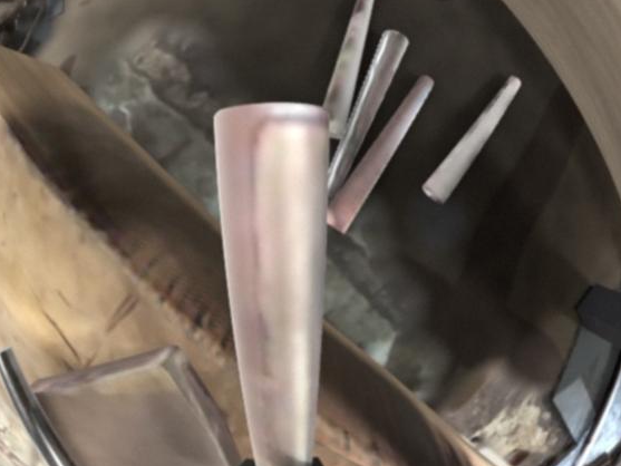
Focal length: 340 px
When the spot at column 128, row 157 and the spot at column 221, row 352 are compared by camera distance, the farther is the spot at column 128, row 157.
Between the pale pink tapered rod seen at column 345, row 213 and the spot at column 275, row 416, the more distant from the lens is the pale pink tapered rod seen at column 345, row 213.
From the viewpoint of this photo, the spot at column 236, row 400 is 146 mm away.
From the lens, the spot at column 171, row 341 is about 141 mm away.
Depth comparison of the spot at column 445, row 171 and the spot at column 287, row 398: the farther is the spot at column 445, row 171.
